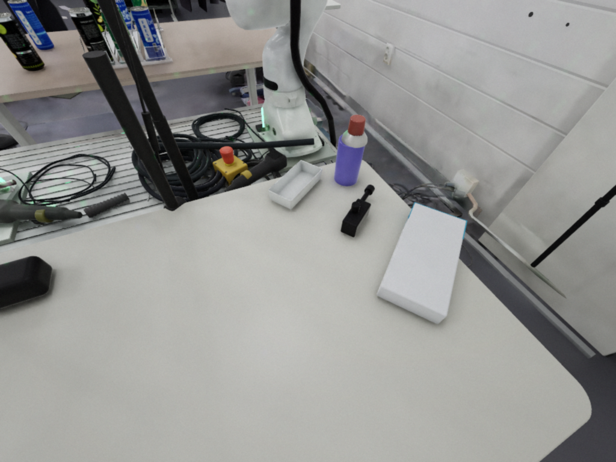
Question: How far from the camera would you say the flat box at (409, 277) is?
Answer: The distance from the camera to the flat box at (409, 277) is 42.4 cm.

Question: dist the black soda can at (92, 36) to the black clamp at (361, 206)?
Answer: Measured in 3D, the distance from the black soda can at (92, 36) to the black clamp at (361, 206) is 95.1 cm.

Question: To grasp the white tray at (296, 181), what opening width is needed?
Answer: Width-wise, the white tray at (296, 181) comes in at 6.4 cm.

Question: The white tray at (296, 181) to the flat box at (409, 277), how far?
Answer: The distance from the white tray at (296, 181) to the flat box at (409, 277) is 32.5 cm.

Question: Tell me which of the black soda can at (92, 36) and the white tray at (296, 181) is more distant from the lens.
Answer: Of the black soda can at (92, 36) and the white tray at (296, 181), the camera is farther from the black soda can.

